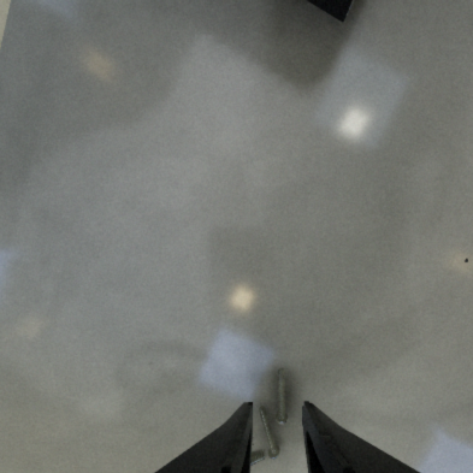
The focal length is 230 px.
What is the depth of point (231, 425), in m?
0.091
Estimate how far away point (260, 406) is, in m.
0.142
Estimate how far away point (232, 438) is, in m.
0.080
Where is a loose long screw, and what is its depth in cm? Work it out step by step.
Pixel: (282, 417)
Edge pixels: (281, 368), (281, 424)
Apparent size = 424 − 368 = 56 px
True size ≈ 3.4 cm
Distance = focal length × true size ÷ apparent size = 230 × 3.4 ÷ 56 = 14.0 cm
